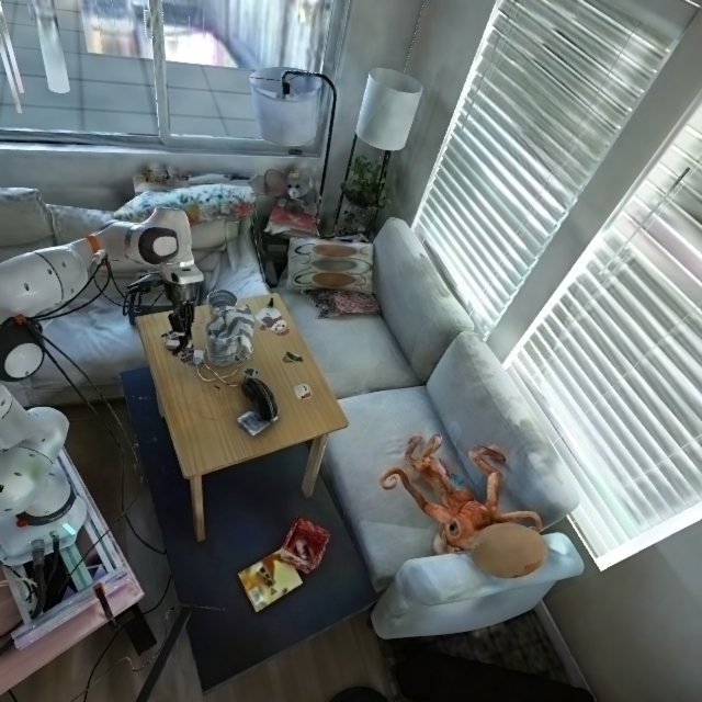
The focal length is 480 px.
depth check: the yellow book located at (264, 587) vs the shelf lamp located at (396, 88), which is farther
The shelf lamp.

depth check: the arc lamp located at (275, 89) vs the striped cloth located at (234, 319), which is farther
The arc lamp.

depth check: the small silvery packet located at (251, 420) vs pixel (154, 545), which is farther
Pixel (154, 545).

depth check: pixel (306, 548) vs pixel (433, 317), which is farther
Pixel (433, 317).

depth check: pixel (200, 274) vs the patterned cushion located at (341, 265), which is farther
The patterned cushion located at (341, 265).

depth check: pixel (454, 89) vs pixel (215, 584), which is farther
Pixel (454, 89).

Determine whether pixel (211, 491) is located at a distance greater than 10 ft from the camera. (yes/no)
No.

What's the 3D distance the small silvery packet located at (251, 420) to the patterned cushion located at (341, 265)?
About 4.5 ft.

